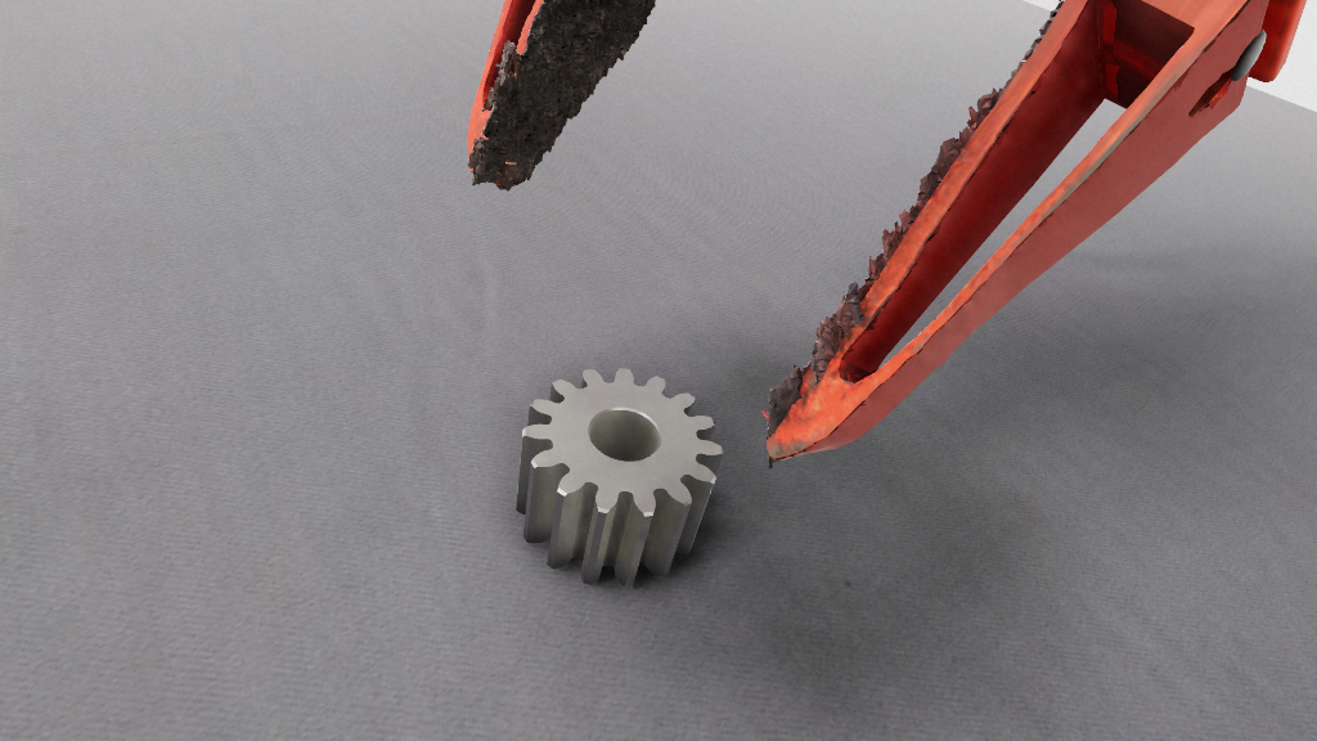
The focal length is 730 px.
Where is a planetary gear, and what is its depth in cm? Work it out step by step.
Location: (653, 463)
Opposite edges: (583, 582), (638, 386)
Apparent span = sqrt((638 - 583)^2 + (582 - 386)^2) = 204 px
Physical span ≈ 4.4 cm
Distance from the camera = focal length * physical span / apparent span = 730 * 4.4 / 204 = 15.7 cm
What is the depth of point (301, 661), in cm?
13.2
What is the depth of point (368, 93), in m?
0.313
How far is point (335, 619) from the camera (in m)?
0.139
